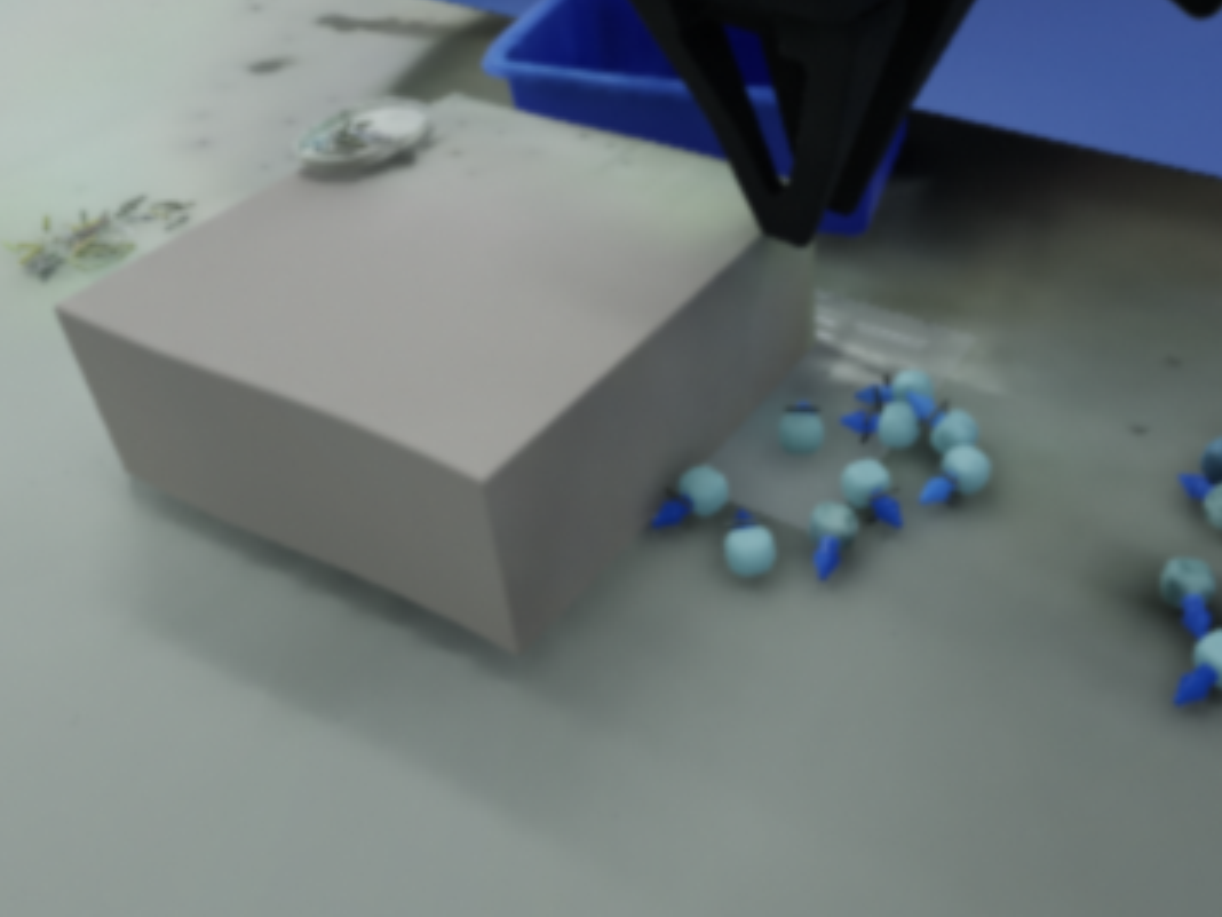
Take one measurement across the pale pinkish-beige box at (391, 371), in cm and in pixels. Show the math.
Physical span ≈ 16.0 cm
Edges: (243, 528), (617, 133)
Span in the image = √((617 − 243)² + (528 − 133)²) = 544 px
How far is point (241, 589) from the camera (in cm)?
33.7
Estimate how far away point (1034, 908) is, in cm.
26.5
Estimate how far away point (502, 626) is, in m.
0.313
